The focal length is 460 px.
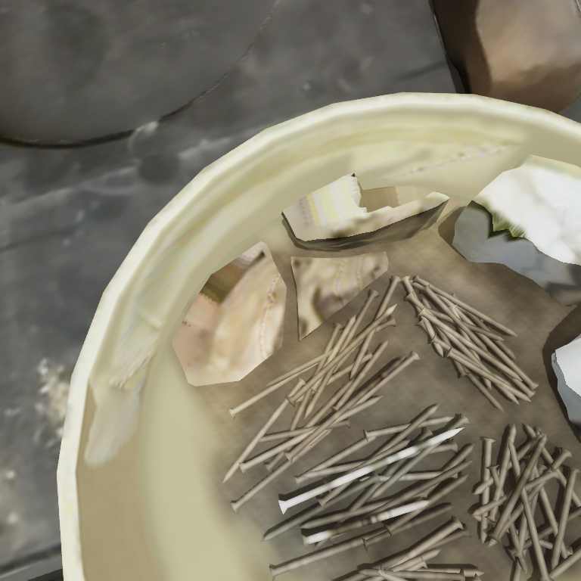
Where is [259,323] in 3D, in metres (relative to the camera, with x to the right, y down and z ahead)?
(-0.013, 0.013, 0.188)

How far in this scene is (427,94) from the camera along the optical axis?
0.18m

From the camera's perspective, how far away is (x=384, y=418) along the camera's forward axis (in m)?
0.19

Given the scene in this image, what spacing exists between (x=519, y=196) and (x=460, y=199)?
5.4 cm

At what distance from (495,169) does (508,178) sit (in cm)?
3.3

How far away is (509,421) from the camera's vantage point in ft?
0.62

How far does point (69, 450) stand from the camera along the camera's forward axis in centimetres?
13.4

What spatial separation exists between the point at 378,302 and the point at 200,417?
91 millimetres

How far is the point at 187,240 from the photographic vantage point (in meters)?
0.17

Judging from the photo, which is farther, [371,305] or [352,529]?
[371,305]

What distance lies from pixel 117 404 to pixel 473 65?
23.0 centimetres

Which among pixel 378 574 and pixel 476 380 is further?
pixel 476 380

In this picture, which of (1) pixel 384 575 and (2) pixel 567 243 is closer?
(1) pixel 384 575

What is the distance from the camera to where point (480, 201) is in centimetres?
17.8

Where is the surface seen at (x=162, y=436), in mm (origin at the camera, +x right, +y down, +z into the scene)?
(-51, 59, 184)

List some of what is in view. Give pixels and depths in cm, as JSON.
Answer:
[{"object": "mottled beige-brown scrap", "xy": [325, 274], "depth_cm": 20.1}, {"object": "jagged curved scrap", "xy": [407, 207], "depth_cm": 18.8}, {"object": "mottled beige scrap", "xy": [234, 302], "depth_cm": 19.4}]

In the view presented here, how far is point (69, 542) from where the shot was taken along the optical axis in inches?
5.00

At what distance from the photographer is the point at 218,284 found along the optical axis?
196 millimetres
